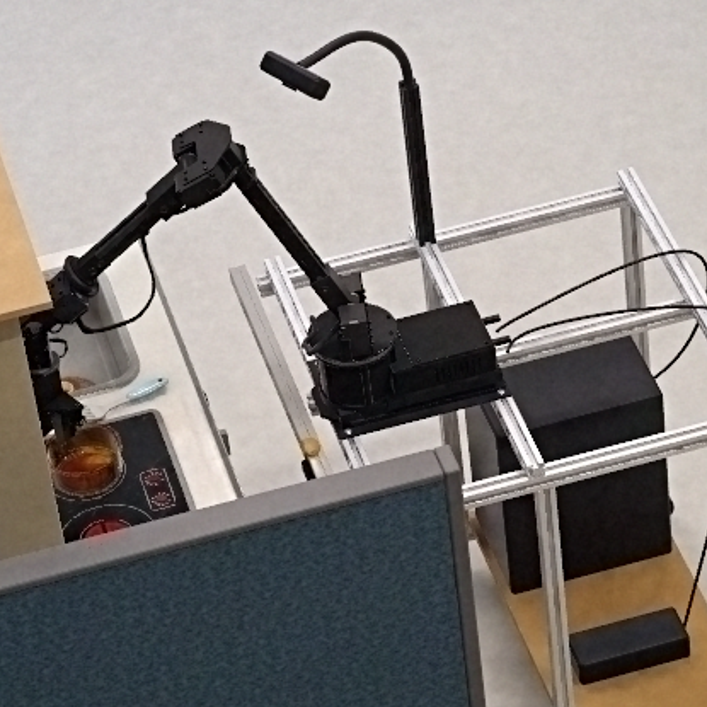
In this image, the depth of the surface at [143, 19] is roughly 5.80 m.
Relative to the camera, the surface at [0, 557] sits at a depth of 3.94 m.
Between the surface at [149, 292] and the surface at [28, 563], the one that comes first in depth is the surface at [28, 563].
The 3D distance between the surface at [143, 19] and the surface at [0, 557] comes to 2.01 m.
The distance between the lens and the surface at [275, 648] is 3.90 m.
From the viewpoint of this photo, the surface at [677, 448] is 4.12 m away.
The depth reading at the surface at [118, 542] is 3.78 m.
